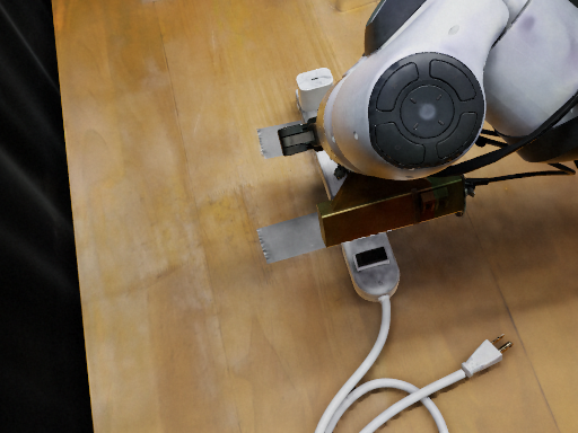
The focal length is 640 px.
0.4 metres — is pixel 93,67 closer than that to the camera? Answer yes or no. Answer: No.
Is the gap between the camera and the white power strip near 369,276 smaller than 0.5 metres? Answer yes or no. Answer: No.
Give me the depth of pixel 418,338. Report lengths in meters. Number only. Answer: 0.680
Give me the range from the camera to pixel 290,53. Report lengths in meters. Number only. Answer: 0.871
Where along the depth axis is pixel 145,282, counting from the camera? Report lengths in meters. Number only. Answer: 0.738
